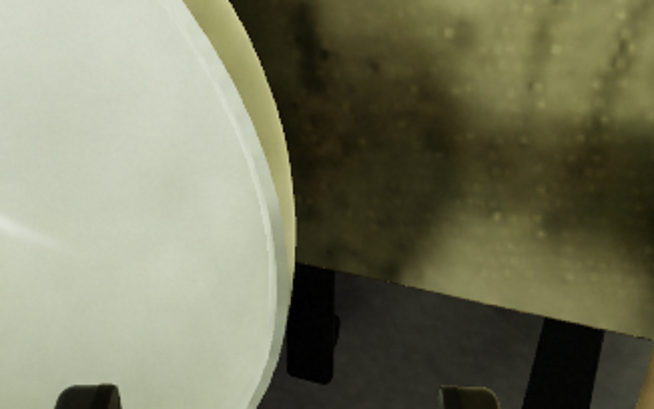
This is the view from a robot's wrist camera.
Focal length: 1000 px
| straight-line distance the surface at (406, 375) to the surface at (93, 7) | 54.3in |
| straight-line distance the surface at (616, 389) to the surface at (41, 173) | 51.2in |
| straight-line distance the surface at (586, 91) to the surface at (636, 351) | 49.6in |
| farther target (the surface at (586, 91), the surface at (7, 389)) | The surface at (7, 389) |
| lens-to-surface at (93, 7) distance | 7.4in |
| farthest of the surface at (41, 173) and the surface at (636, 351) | The surface at (636, 351) |
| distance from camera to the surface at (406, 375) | 60.0in |
